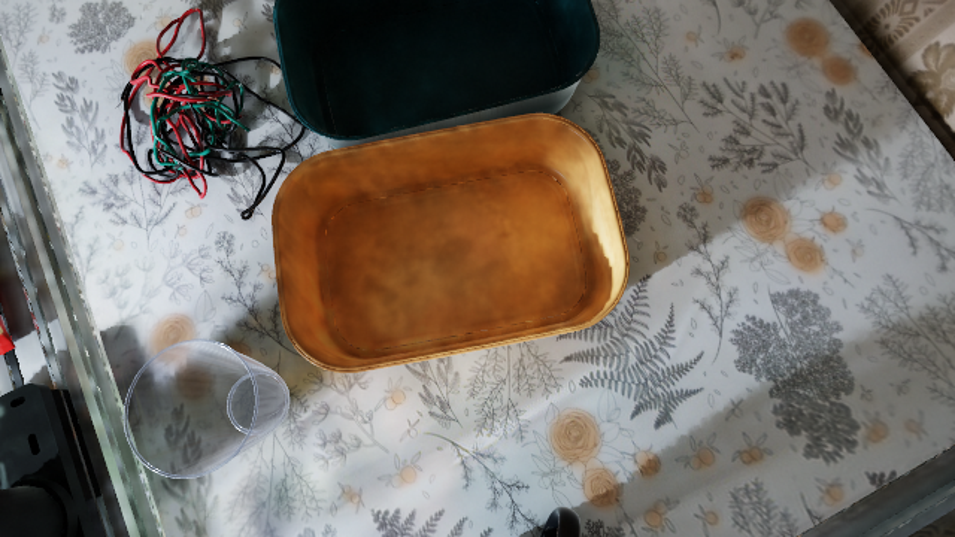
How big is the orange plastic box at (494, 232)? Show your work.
Real span ≈ 24.9 cm
Opposite edges: (276, 274), (619, 209)
Span in pixels = √((619 - 276)² + (274 - 209)²) = 349 px
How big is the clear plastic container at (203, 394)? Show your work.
Real span ≈ 8.4 cm
Opposite edges: (163, 349), (235, 457)
Span in pixels = √((235 - 163)² + (457 - 349)²) = 130 px
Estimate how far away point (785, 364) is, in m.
0.405
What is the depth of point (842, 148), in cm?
44.3
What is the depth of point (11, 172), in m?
0.458
